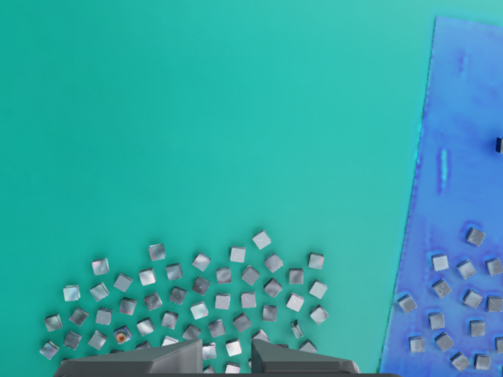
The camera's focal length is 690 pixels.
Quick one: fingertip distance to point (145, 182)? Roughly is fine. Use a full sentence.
Point (145, 182) lies roughly 4 in from the fingertips.
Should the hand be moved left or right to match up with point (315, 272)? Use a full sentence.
To center on point (315, 272), the arm must translate right.
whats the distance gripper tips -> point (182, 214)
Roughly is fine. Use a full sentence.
The distance separating point (182, 214) from the fingertips is 3 in.
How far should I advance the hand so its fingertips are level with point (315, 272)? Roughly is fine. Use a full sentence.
The forward distance from the fingertips along the gripper's axis to point (315, 272) is 3 in.
